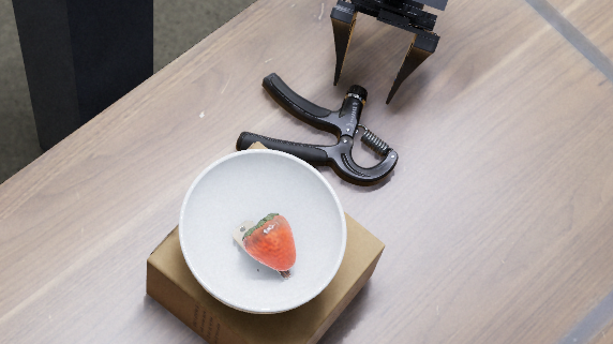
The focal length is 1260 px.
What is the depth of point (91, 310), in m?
1.173
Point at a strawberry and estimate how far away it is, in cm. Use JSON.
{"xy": [275, 254], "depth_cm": 105.9}
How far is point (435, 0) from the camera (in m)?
1.117
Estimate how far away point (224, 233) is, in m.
1.103
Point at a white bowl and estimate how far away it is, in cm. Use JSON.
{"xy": [210, 198], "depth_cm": 109.5}
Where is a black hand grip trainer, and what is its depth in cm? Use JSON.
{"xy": [346, 166], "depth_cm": 123.5}
